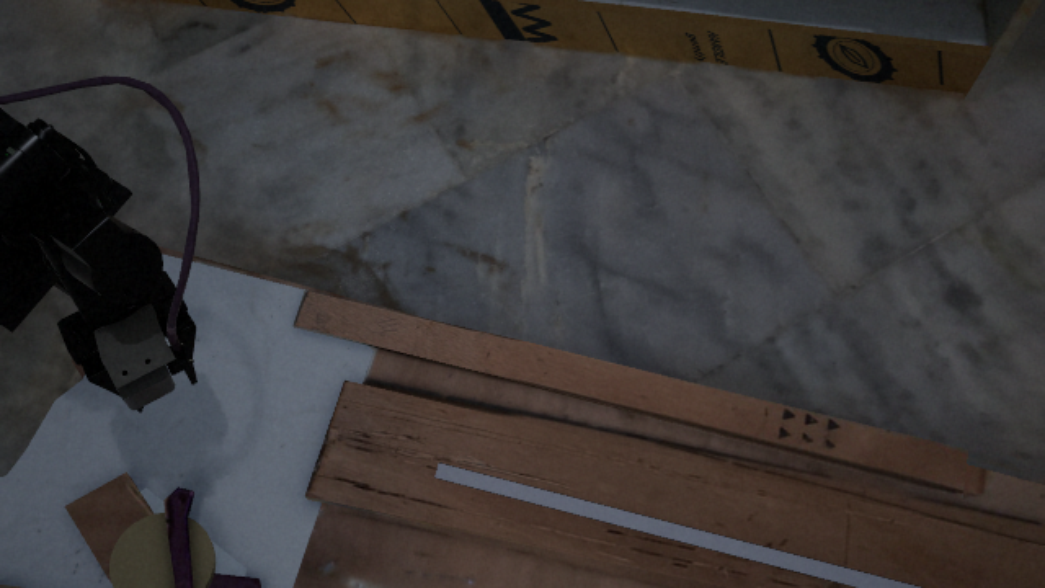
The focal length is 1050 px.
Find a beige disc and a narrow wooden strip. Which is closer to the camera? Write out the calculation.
Beige disc: pixel (147, 569), depth ≈ 104.3 cm
Narrow wooden strip: pixel (348, 325), depth ≈ 118.2 cm
Compare the depths: 104.3 < 118.2
Closer to the camera: beige disc
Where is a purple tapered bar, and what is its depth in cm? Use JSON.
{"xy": [178, 508], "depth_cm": 106.2}
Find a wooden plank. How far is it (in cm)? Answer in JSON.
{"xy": [373, 433], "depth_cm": 112.1}
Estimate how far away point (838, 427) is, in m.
1.124
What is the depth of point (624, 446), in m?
1.109
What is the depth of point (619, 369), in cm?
115.4
